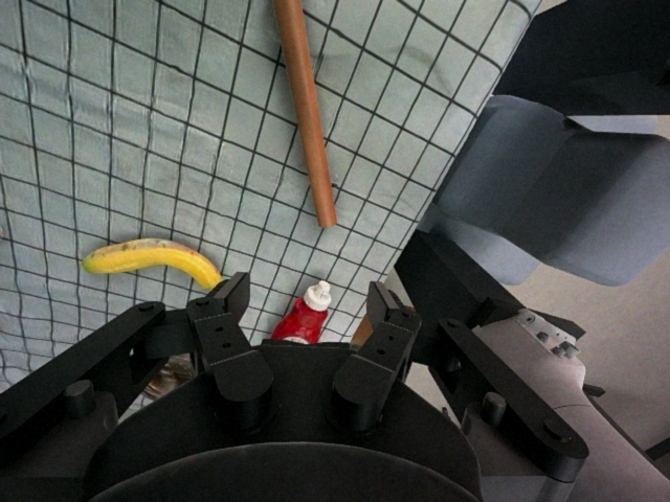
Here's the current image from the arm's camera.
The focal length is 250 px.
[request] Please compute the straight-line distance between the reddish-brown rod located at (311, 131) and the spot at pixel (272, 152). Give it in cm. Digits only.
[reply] 6
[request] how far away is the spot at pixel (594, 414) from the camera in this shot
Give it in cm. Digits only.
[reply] 31
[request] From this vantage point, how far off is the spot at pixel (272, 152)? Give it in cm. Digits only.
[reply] 30
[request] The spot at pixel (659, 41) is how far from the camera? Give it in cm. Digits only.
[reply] 29
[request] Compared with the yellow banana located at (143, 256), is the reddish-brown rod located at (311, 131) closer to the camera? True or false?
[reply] True.
